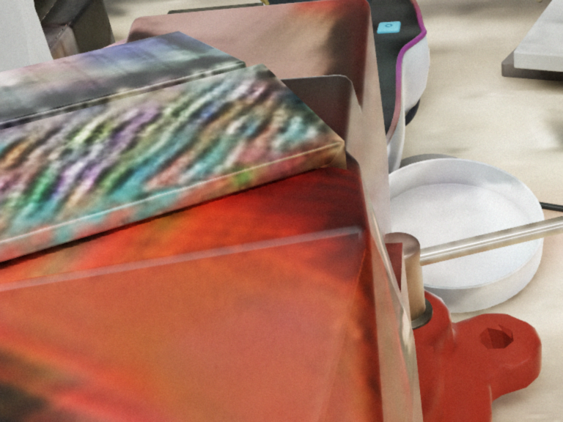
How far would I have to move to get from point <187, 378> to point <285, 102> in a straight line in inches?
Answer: ~2.7 inches
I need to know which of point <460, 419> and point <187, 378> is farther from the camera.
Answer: point <460, 419>
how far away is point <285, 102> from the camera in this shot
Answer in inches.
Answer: ~9.5 inches
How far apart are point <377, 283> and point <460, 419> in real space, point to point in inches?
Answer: ~5.8 inches
